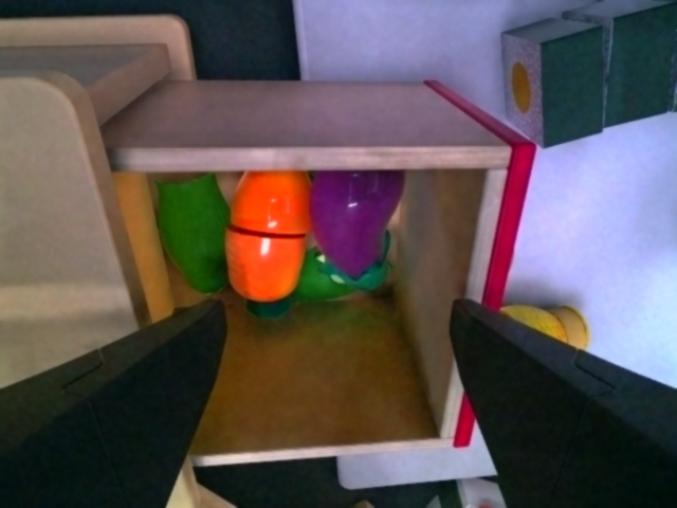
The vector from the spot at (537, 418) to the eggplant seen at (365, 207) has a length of 3.9 inches.
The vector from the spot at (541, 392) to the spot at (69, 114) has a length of 3.8 inches.
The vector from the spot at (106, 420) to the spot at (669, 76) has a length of 7.5 inches.
